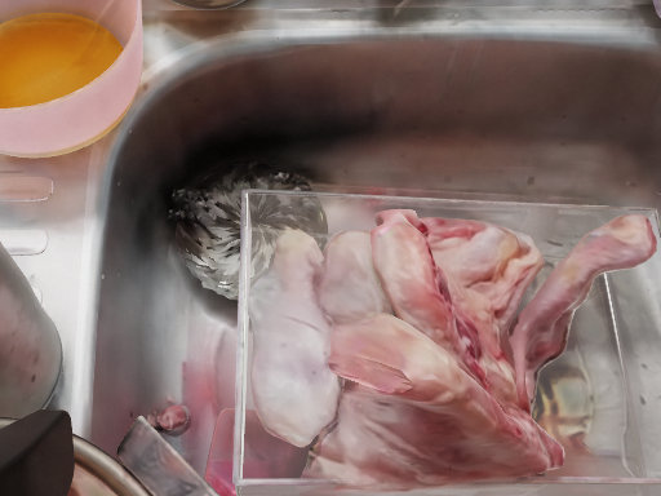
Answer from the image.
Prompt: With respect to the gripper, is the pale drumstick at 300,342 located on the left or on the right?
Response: Should be left.

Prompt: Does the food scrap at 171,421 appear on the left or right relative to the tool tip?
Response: It's left for the food scrap at 171,421.

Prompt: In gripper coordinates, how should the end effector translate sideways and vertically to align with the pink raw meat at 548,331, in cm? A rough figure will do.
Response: Aligning the claw with the pink raw meat at 548,331 in gripper coordinates takes 14 centimeters right and 15 centimeters down.

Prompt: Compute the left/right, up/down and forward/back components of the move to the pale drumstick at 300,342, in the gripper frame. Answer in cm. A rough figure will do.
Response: Shift 2 centimeters left, 12 centimeters down and 29 centimeters forward.

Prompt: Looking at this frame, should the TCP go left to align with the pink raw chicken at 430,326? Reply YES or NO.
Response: NO

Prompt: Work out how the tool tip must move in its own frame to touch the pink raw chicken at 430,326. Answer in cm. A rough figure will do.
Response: The TCP reaches the pink raw chicken at 430,326 after a tool-frame translation of 4 centimeters right, 10 centimeters down and 27 centimeters forward.

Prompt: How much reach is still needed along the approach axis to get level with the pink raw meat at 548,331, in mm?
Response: Still 366 millimeters.

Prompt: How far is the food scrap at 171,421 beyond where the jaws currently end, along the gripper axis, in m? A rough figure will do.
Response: About 0.32 meters.

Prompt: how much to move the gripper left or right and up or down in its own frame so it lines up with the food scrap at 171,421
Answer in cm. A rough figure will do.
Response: The in-plane displacement from the gripper axis to the food scrap at 171,421 amounts to 10 centimeters left and 19 centimeters down.

